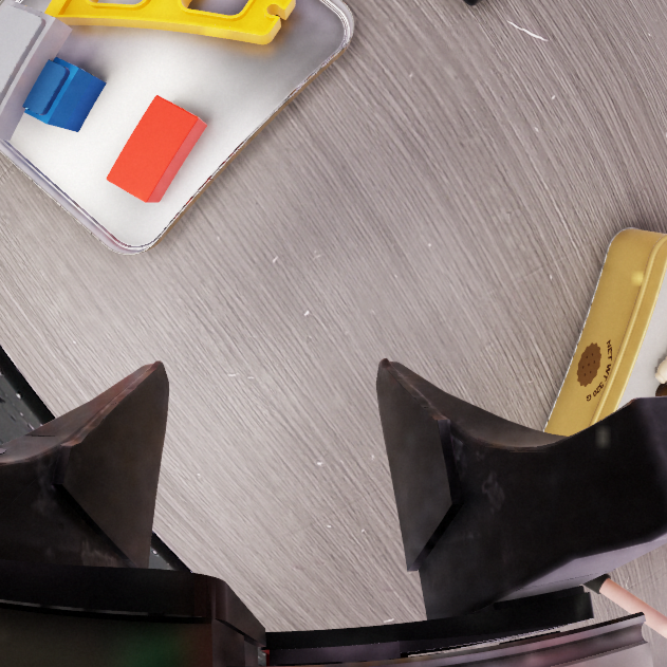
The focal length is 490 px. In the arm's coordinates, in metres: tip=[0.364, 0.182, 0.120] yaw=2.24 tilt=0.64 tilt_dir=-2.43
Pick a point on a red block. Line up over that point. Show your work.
Red block: at (164, 127)
Spot straight below the gripper: (282, 286)
Gap right in the picture ≈ -0.054 m
Gap up in the picture ≈ 0.087 m
Picture right, in the arm's axes = (cos(yaw), sin(yaw)) = (cos(2.24), sin(2.24)) = (-0.620, 0.784)
Picture up, in the arm's axes = (-sin(yaw), cos(yaw)) = (-0.784, -0.620)
Move = gap right * picture right + gap up * picture up = -0.054 * (-0.620, 0.784) + 0.087 * (-0.784, -0.620) = (-0.035, -0.096) m
Target = tip + move = (0.364, 0.182) + (-0.035, -0.096) = (0.329, 0.086) m
Length of the move = sqrt((-0.035)^2 + (-0.096)^2) = 0.102 m
Lined up before the move (within 0.02 m)? 0.102 >= 0.02, so no
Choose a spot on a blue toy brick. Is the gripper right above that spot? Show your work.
Blue toy brick: at (58, 81)
Spot straight below the gripper: (282, 286)
Gap right in the picture ≈ -0.102 m
Gap up in the picture ≈ 0.116 m
Picture right, in the arm's axes = (cos(yaw), sin(yaw)) = (cos(2.24), sin(2.24)) = (-0.620, 0.784)
Picture up, in the arm's axes = (-sin(yaw), cos(yaw)) = (-0.784, -0.620)
Move = gap right * picture right + gap up * picture up = -0.102 * (-0.620, 0.784) + 0.116 * (-0.784, -0.620) = (-0.028, -0.152) m
Target = tip + move = (0.364, 0.182) + (-0.028, -0.152) = (0.336, 0.030) m
Length of the move = sqrt((-0.028)^2 + (-0.152)^2) = 0.155 m
Lined up (within 0.02 m)? 0.155 >= 0.02, so no
